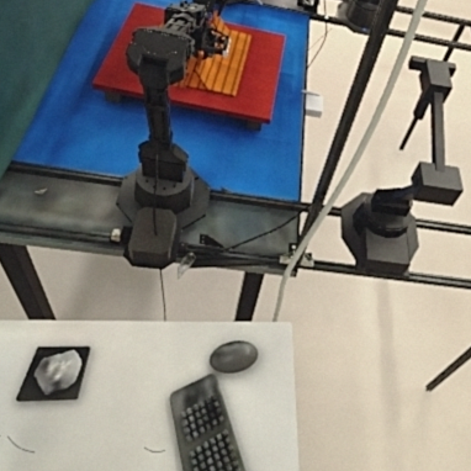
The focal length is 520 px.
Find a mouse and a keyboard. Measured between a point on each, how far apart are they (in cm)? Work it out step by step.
Mouse: pixel (220, 358), depth ≈ 104.3 cm
Keyboard: pixel (194, 423), depth ≈ 96.3 cm
Difference across the image ≈ 10.2 cm
Depth difference = 104.3 - 96.3 = 8.0 cm
Total distance = √(difference across the image² + depth difference²) = √(10.2² + 8.0²) = 13.0 cm
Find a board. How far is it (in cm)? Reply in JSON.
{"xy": [259, 68], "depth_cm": 152.3}
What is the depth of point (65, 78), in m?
1.440
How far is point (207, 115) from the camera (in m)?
1.465
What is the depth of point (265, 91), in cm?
146.5
